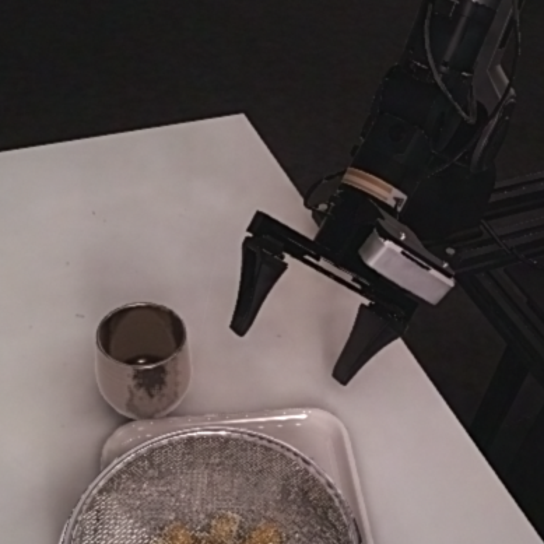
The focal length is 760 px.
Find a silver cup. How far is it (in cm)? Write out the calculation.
Location: (143, 337)
Opposite edges: (144, 302), (144, 419)
Apparent size = 419 - 302 = 117 px
Physical size: about 9.2 cm
Distance from the camera = focal length * physical size / apparent size = 760 * 9.2 / 117 = 59.8 cm
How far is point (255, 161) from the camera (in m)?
0.871
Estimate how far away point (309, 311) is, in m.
0.724
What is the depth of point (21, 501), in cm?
55.9
